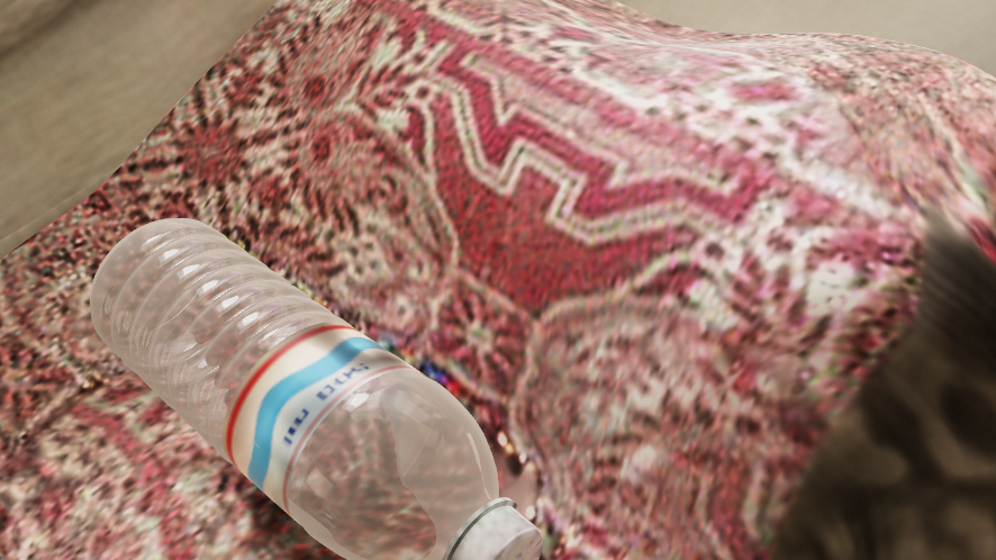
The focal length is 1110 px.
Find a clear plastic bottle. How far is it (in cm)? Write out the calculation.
Position in the image: (349, 478)
Edge pixels: (232, 464), (346, 322)
Size in the image = sqrt((346 - 232)**2 + (464 - 322)**2) = 182 px
Actual size ~ 5.9 cm
Distance from the camera = focal length * actual size / size in the image = 1110 * 5.9 / 182 = 36.0 cm
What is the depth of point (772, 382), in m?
0.313
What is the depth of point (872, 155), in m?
0.309
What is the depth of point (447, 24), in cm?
42.4
